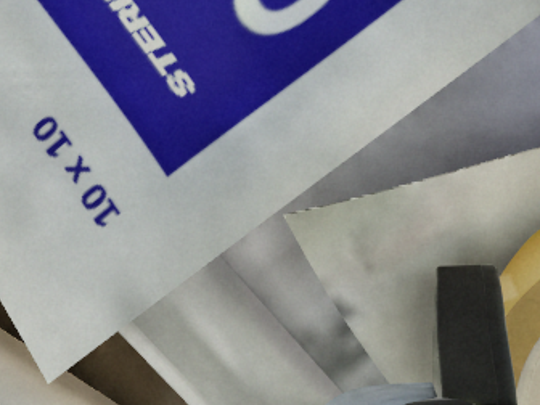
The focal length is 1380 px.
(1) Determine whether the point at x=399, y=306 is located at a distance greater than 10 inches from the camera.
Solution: no
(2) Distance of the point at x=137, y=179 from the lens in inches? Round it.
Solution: 5 inches
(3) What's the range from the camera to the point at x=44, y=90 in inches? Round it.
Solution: 6 inches
